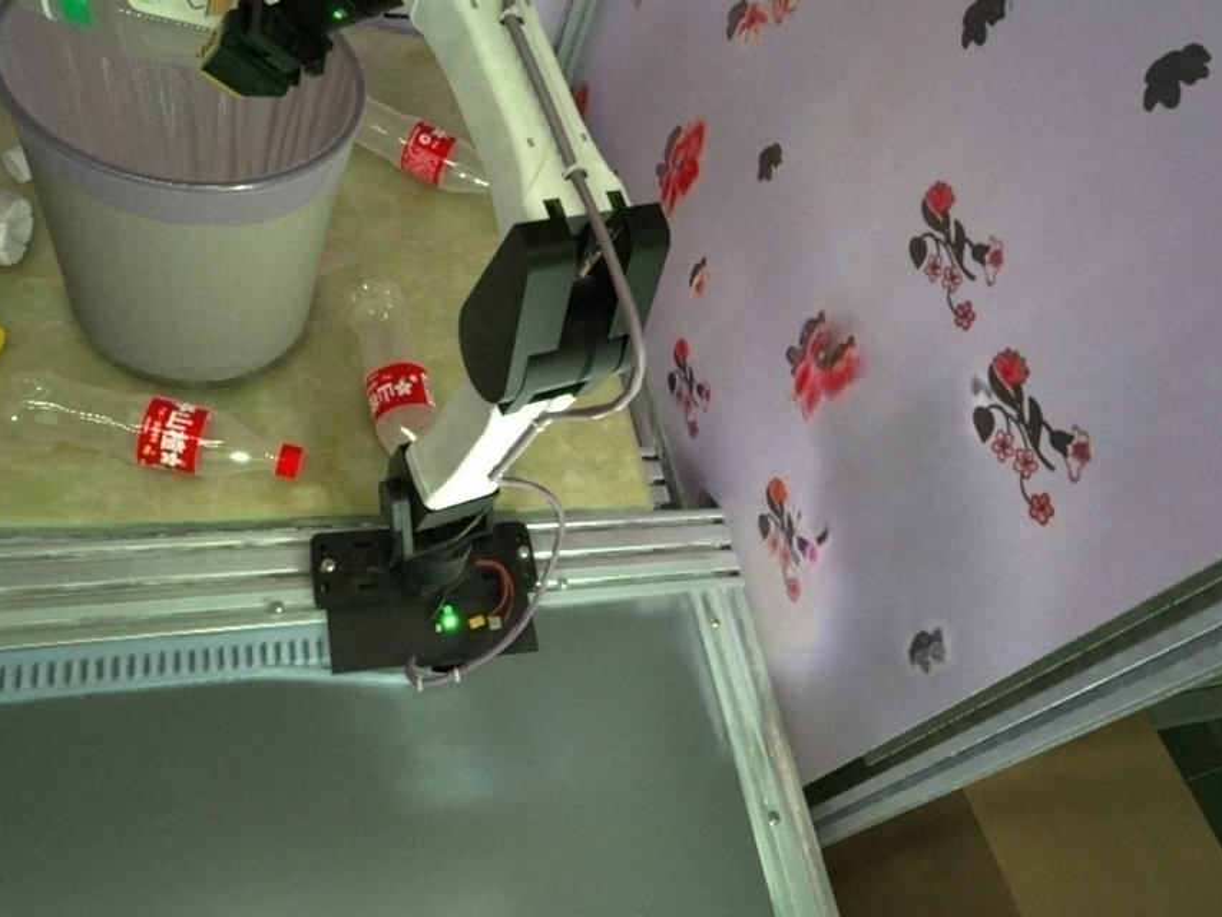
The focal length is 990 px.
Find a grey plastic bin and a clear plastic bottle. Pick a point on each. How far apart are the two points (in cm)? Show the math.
Grey plastic bin: at (112, 264), depth ~ 76.7 cm
Clear plastic bottle: at (406, 386), depth ~ 92.2 cm
Offset in the image plane ~ 21.4 cm
Depth offset = 92.2 - 76.7 = 15.5 cm
Total distance = sqrt(offset in the image plane**2 + depth offset**2) = sqrt(21.4**2 + 15.5**2) = 26.4 cm
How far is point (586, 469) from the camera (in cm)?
101.1
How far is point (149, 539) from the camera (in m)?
0.830
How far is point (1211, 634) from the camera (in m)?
0.561
